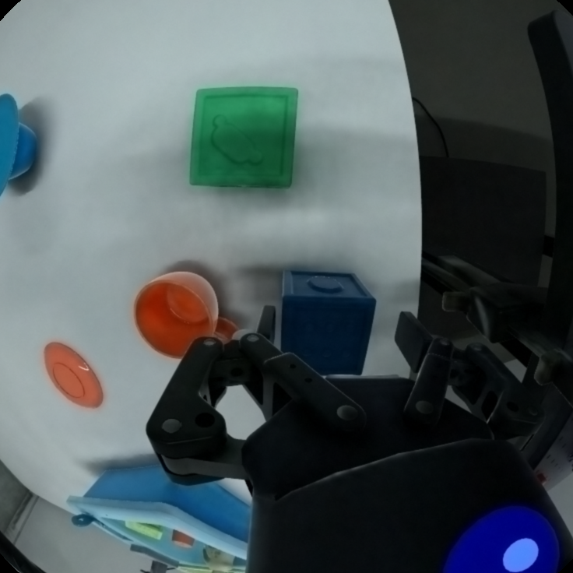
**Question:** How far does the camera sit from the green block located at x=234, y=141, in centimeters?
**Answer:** Maybe 12.0 centimeters.

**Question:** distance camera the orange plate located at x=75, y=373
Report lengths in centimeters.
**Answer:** The camera is 22.8 centimeters from the orange plate located at x=75, y=373.

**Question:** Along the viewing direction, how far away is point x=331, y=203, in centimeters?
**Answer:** Close to 18.2 centimeters.

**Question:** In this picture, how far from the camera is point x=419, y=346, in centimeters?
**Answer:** I'd say 12.8 centimeters.

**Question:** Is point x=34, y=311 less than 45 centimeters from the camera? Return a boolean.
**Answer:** True

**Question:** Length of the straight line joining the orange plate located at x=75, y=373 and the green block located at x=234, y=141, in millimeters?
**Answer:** The distance is about 290 millimeters.

